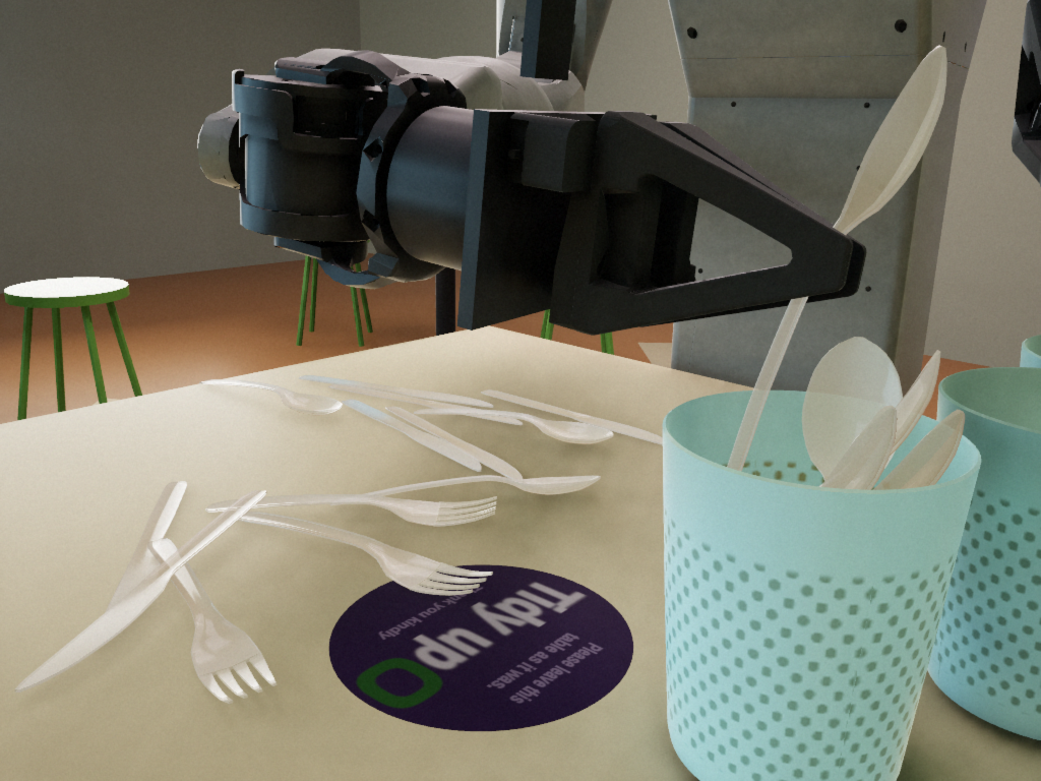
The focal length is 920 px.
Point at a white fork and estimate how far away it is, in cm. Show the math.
Position in the image: (231, 649)
Opposite edges: (191, 655), (231, 623)
Size in the image = sqrt((231 - 191)^2 + (655 - 623)^2) = 51 px
Real size ≈ 2.0 cm
Depth = focal length * real size / size in the image = 920 * 2.0 / 51 = 36.1 cm
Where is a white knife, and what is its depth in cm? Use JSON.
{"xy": [97, 641], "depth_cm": 34.8}
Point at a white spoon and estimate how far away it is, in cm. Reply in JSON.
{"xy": [891, 149], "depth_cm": 24.0}
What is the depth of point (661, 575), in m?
0.424
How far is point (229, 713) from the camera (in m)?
0.321
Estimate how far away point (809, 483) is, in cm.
32.5
